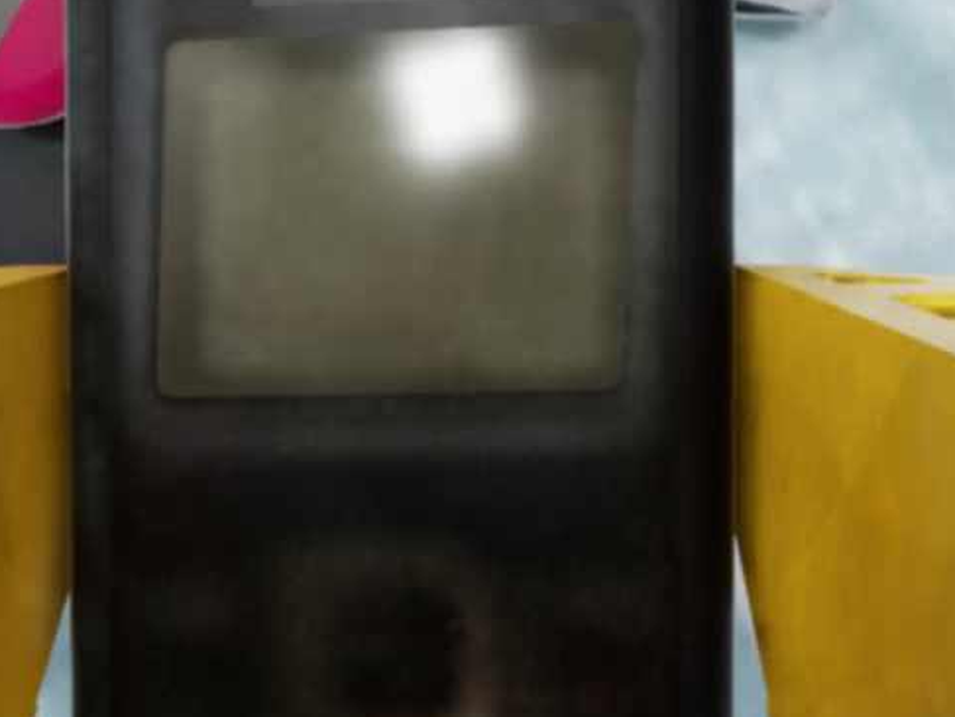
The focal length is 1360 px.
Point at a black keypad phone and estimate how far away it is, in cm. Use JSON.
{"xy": [374, 250], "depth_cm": 8.9}
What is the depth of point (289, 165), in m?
0.089
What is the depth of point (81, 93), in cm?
8.9
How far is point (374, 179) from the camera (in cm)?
8.9
